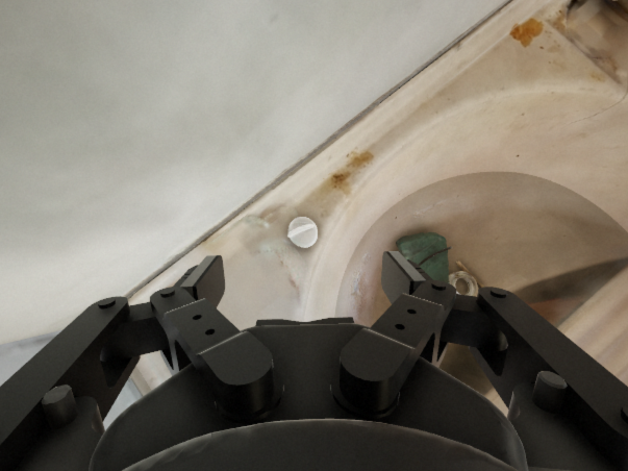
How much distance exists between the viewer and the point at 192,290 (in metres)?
0.108

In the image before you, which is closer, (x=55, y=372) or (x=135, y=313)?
(x=55, y=372)

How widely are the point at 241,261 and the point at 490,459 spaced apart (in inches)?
8.63

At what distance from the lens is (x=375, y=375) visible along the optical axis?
0.055 m

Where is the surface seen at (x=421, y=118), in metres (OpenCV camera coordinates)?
(0.097, -0.108, 0.253)

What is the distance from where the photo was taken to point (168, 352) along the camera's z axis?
9.9cm

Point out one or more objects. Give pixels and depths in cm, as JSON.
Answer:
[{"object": "small white plug", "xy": [303, 238], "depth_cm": 22.4}]

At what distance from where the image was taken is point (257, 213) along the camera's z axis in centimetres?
22.2

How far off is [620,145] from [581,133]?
39 mm

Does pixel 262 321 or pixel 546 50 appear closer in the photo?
pixel 262 321

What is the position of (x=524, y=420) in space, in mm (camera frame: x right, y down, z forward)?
(46, 40, 63)

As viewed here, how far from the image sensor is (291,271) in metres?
0.232

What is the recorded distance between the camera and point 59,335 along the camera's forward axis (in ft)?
0.256

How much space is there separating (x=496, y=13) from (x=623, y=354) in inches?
14.78

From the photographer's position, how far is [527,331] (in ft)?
0.264

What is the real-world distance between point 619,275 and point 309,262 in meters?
0.385

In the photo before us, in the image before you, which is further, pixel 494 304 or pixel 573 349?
pixel 494 304

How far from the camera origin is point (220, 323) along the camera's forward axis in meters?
0.075
